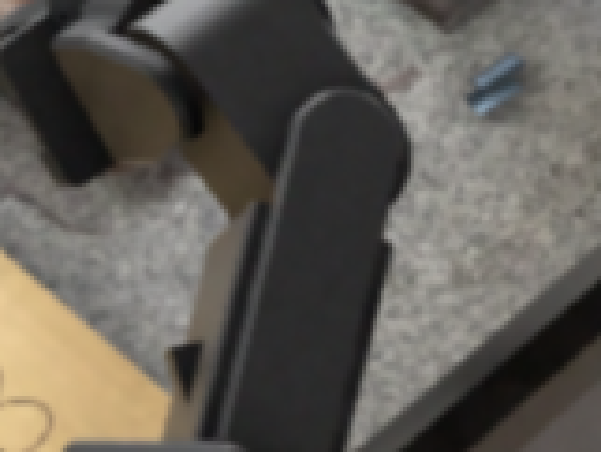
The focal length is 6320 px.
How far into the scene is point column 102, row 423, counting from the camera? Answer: Around 8.4 ft.
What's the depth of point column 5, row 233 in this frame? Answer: 8.6 ft.
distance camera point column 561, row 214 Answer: About 8.6 ft.
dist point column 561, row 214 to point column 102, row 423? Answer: It comes to 0.7 ft.
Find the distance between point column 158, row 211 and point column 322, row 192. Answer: 1.0 ft or so.
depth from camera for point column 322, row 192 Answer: About 7.7 ft.
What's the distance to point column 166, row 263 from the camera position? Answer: It's 8.6 ft away.
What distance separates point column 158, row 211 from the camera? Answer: It's 8.6 ft away.
